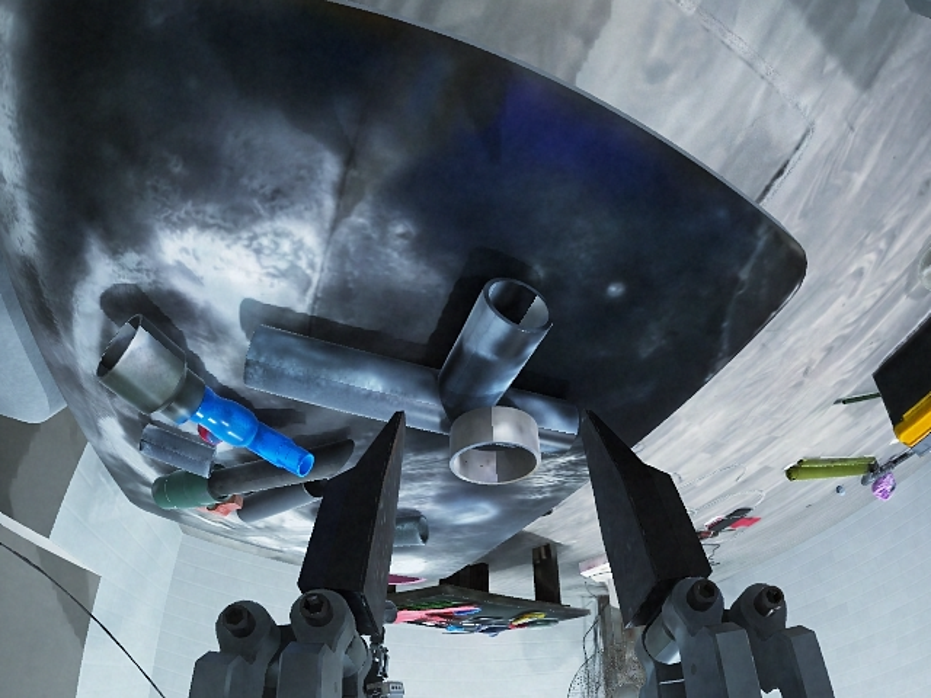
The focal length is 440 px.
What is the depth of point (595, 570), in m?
1.401
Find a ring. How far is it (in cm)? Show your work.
Pixel: (527, 463)
Edge pixels: (449, 444), (539, 444)
Size in pixels = 539 - 449 = 90 px
True size ≈ 4.2 cm
Distance = focal length · true size / size in pixels = 440 · 4.2 / 90 = 20.5 cm
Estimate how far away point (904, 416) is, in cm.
55.2
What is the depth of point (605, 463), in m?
0.095
